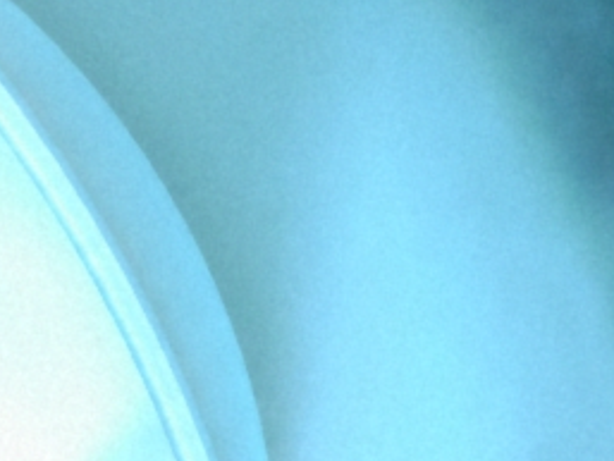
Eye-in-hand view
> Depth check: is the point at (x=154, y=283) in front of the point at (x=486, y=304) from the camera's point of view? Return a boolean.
True
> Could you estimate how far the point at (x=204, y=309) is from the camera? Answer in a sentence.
The distance from the camera to the point at (x=204, y=309) is 111 mm.
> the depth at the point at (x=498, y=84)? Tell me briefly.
The point at (x=498, y=84) is at a depth of 131 mm.
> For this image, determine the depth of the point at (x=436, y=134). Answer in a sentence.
The estimated depth of the point at (x=436, y=134) from the camera is 133 mm.
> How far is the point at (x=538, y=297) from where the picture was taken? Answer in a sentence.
The photo places the point at (x=538, y=297) at a depth of 133 mm.
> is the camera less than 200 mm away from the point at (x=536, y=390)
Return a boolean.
True
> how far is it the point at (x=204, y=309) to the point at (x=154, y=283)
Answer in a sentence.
Measured point to point, the point at (x=204, y=309) and the point at (x=154, y=283) are 19 mm apart.
